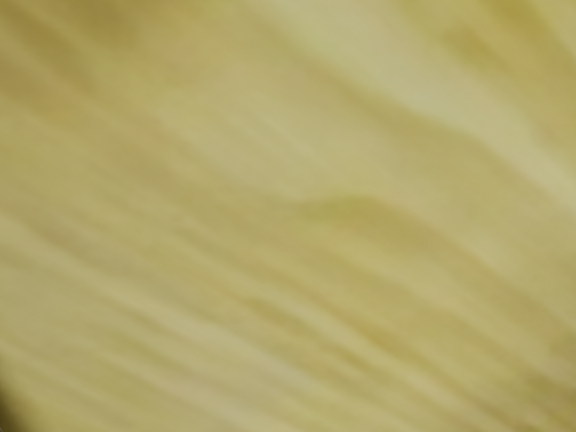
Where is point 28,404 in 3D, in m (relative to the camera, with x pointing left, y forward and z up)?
(0.044, 0.210, -0.032)

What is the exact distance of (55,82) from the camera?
0.17 meters

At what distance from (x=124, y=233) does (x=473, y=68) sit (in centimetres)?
6.0

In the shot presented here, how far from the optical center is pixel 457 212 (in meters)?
0.21

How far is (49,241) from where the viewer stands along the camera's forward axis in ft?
0.62

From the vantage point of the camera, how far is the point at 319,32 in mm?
179

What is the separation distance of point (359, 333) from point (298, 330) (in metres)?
0.01

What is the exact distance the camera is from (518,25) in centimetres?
18.9

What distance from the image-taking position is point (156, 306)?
0.20m

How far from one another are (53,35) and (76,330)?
0.06m

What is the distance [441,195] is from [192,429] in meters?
0.06

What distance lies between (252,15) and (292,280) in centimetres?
5.3

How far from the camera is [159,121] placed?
181mm

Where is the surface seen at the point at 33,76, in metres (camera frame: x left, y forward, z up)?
(0.035, 0.170, 0.019)

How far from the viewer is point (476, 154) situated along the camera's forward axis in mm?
203

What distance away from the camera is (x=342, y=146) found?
0.19 meters

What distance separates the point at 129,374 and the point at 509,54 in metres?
0.08

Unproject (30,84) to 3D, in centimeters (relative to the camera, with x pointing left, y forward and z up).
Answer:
(3.6, 17.1, 1.8)
